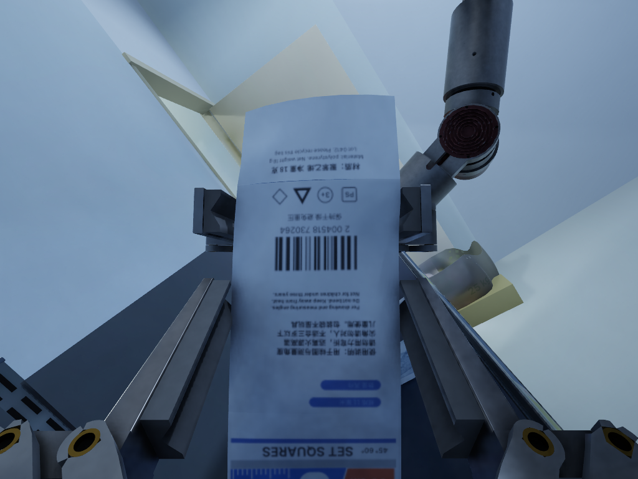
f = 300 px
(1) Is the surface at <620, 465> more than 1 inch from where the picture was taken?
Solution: yes
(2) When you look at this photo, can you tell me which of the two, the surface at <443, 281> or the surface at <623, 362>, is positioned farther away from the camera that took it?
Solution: the surface at <443, 281>
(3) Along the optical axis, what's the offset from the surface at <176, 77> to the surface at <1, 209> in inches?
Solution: approximately -45.6 inches
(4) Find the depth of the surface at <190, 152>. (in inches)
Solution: approximately 42.2 inches
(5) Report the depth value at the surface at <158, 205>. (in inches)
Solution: approximately 26.8 inches
